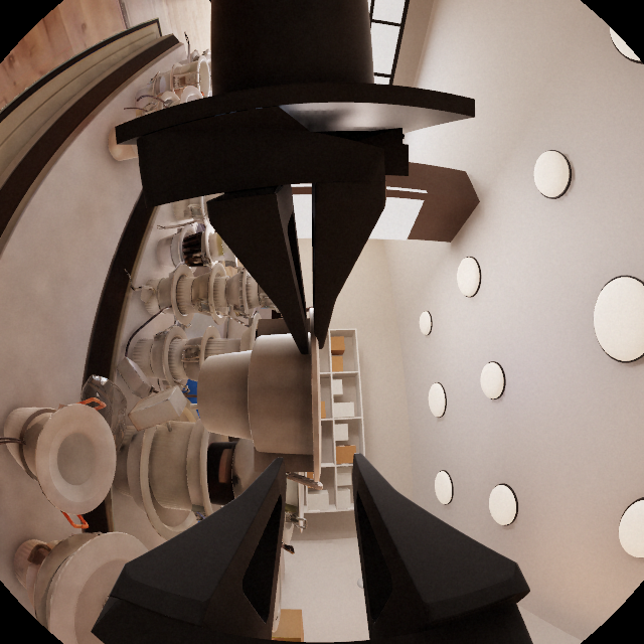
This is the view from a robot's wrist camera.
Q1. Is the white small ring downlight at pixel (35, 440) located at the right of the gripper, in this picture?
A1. no

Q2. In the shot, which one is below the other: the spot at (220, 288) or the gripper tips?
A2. the gripper tips

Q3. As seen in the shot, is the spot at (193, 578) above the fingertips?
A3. no

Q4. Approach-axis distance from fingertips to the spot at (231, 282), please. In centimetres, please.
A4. 35.1

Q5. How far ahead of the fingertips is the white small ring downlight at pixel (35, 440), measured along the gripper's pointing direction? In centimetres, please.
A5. 1.0

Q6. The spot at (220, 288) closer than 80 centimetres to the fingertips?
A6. yes

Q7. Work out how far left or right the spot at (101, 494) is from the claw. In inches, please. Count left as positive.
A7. 7.2

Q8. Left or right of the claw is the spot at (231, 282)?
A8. left

